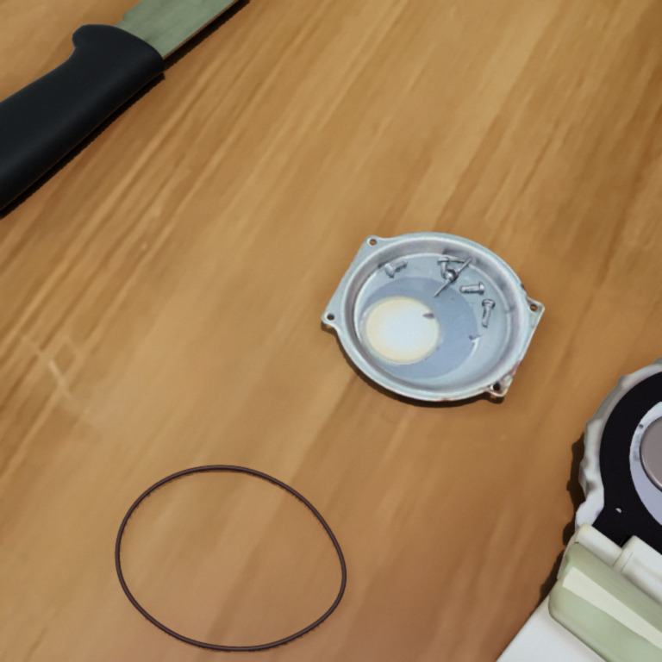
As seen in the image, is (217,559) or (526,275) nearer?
(217,559)

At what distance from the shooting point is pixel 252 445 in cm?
26.8

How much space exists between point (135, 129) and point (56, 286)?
0.159 ft

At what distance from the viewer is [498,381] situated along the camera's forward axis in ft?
0.90

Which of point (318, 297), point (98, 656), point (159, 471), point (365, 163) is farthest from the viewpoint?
point (365, 163)

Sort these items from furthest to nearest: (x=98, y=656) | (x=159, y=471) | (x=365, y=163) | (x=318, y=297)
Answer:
(x=365, y=163)
(x=318, y=297)
(x=159, y=471)
(x=98, y=656)

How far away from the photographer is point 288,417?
27.1 cm

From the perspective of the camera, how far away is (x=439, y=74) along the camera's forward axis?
32.5 cm

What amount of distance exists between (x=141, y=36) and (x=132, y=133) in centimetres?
2.7

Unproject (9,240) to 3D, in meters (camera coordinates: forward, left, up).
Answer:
(0.292, 0.074, 0.021)

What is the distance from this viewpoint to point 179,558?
0.25 m

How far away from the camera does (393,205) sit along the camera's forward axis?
30.2cm

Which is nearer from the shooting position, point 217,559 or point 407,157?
point 217,559

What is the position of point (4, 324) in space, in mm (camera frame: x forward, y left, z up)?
(281, 72, 1)

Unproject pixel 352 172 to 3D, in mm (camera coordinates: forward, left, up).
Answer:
(307, -5, 38)

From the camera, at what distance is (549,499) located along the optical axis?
0.26 meters

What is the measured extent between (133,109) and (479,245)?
0.306ft

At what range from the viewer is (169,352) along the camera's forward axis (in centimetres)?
27.9

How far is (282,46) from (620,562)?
0.16 m

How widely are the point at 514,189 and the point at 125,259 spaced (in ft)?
0.31

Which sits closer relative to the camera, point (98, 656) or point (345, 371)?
point (98, 656)

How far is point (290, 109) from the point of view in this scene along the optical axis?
1.038 ft

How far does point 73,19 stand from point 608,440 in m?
0.18
